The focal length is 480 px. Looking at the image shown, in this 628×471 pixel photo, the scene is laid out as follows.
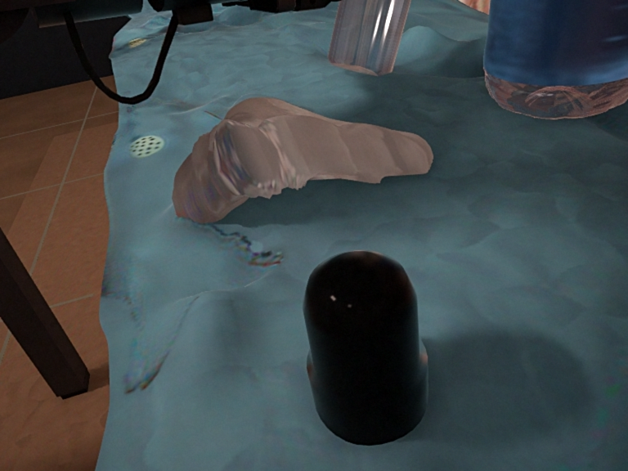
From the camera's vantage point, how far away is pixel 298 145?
211 millimetres

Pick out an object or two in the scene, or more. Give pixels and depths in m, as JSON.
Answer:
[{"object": "small black bottle cap", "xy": [370, 311], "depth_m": 0.105}]

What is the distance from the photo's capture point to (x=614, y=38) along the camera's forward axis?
231mm

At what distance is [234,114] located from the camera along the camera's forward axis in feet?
0.815

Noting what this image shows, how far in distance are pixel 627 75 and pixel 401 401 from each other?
0.220m

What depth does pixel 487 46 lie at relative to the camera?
0.901 feet

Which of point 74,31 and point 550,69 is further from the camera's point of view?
point 550,69

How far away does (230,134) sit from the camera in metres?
0.190

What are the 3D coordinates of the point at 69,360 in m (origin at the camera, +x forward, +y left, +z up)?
(0.715, 0.367, -0.187)

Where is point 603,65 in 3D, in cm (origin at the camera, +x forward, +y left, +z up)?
(23.6, -14.3, 8.4)

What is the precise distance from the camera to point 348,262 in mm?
114

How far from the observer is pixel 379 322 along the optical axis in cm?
10.6

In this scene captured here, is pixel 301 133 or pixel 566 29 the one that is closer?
pixel 301 133

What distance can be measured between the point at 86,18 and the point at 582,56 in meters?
0.242

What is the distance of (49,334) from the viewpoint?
675mm

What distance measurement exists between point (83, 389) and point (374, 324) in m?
0.772

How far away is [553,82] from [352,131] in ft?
0.364

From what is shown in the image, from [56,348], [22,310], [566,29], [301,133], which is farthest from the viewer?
[56,348]
